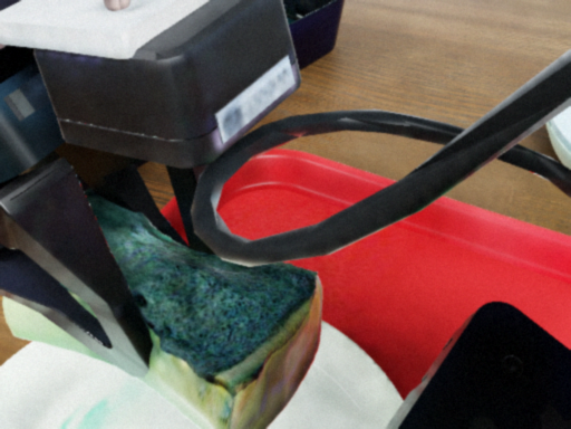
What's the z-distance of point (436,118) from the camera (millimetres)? About 489 mm.
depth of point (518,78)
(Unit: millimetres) About 525 mm.
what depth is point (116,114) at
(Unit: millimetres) About 151 mm.
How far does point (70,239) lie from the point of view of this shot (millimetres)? About 194 mm.
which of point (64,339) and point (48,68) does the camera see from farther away Point (64,339).
